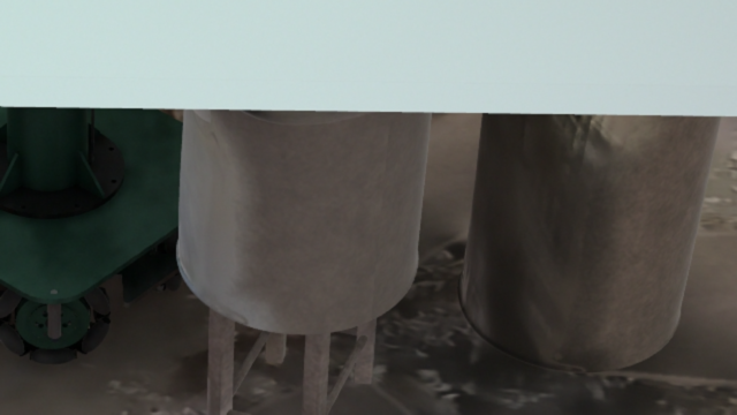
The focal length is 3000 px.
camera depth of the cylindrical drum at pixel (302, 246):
4.37 meters
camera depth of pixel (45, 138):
4.76 meters
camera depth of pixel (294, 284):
4.42 meters
